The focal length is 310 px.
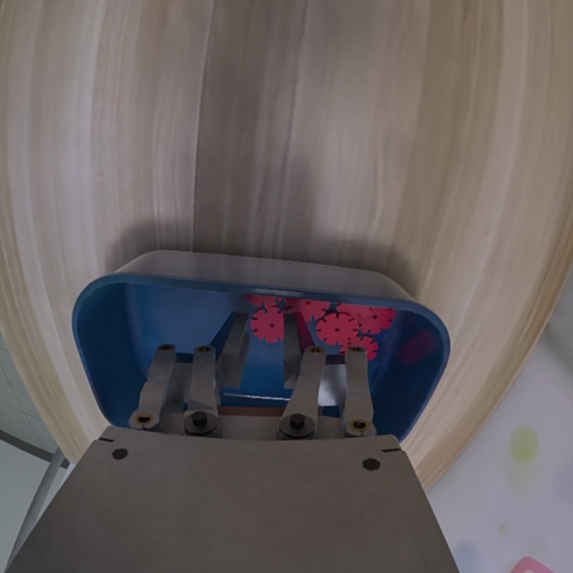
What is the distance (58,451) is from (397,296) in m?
0.625

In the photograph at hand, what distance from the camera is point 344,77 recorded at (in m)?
0.160

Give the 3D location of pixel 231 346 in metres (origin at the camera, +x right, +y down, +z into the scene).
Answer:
(-0.027, 0.030, 0.152)

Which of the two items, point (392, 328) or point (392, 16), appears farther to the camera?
point (392, 328)

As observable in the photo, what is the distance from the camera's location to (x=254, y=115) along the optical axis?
0.170 metres

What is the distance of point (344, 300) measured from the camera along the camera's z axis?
6.04 inches

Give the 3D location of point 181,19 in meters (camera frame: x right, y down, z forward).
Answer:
(-0.065, -0.168, 0.136)

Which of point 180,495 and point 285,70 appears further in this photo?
point 285,70

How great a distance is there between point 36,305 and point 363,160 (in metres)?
0.305

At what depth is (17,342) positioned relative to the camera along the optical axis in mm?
249

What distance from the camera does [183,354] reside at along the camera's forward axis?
0.138 meters

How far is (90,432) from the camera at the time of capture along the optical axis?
317 mm

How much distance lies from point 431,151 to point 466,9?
11.8 cm

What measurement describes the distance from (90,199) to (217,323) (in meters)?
0.135

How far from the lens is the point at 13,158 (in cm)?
16.6

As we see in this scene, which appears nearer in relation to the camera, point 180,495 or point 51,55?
point 180,495

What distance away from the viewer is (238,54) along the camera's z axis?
151 millimetres

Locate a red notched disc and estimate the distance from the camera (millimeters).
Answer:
[262, 325], 233 millimeters
